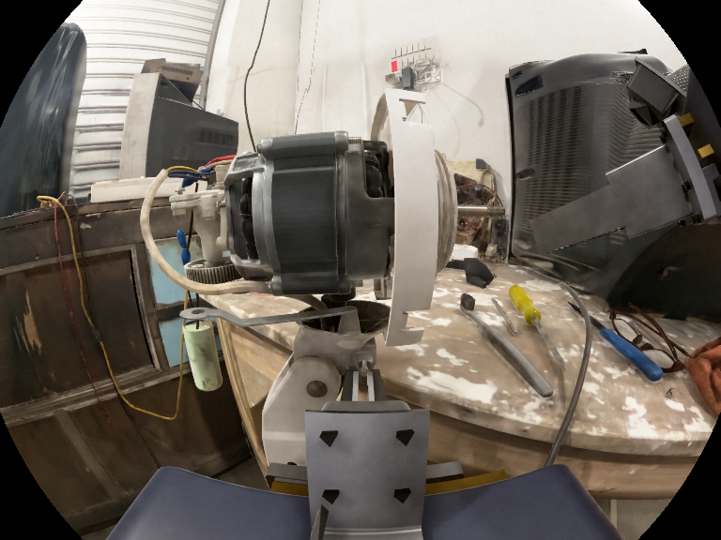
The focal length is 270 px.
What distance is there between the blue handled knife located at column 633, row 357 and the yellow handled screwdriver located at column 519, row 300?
Approximately 6.8 in.
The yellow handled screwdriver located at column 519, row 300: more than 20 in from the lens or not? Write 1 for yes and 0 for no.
0
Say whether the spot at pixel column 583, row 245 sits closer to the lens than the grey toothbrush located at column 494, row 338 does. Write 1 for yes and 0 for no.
0
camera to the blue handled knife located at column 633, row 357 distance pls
6.2 in, roughly.
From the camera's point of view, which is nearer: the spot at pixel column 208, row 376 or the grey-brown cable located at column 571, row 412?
The grey-brown cable located at column 571, row 412 is the nearer one.
